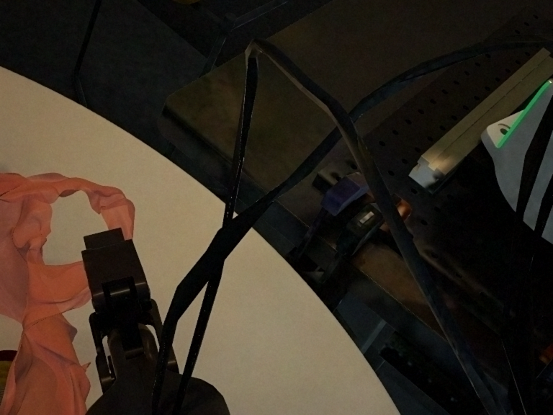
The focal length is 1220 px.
Find the distance between point x=525, y=22 and the camera. Give it in millimeters. Write numbers in words. one thousand three hundred twenty-one millimetres
What's the range from the camera to point x=543, y=264? Give it in millimeters. Write numbers in words. one thousand forty-eight millimetres
distance from camera to point x=311, y=357? Give it in millimeters. Write numbers in words. eight hundred forty-four millimetres
What's the z-distance of point x=478, y=143 from the camera? Give it in millimeters. Write numbers in words. one thousand eighty-nine millimetres
